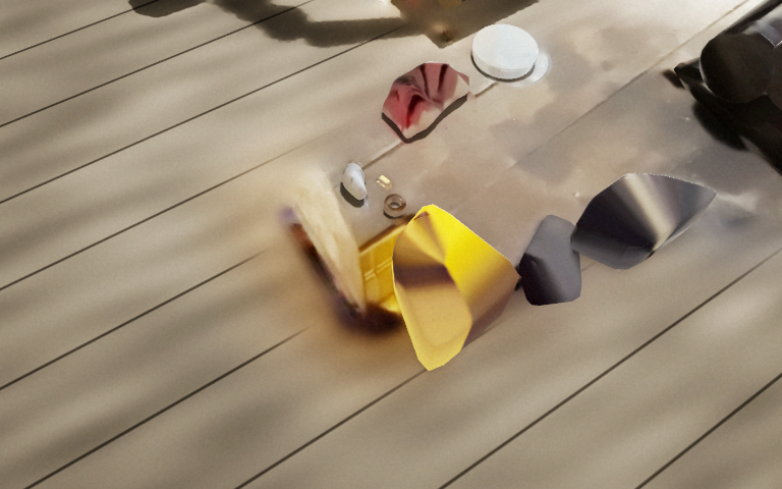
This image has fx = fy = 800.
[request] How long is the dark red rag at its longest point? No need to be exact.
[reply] 0.2 meters
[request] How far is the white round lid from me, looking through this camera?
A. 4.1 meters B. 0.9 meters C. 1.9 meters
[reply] C
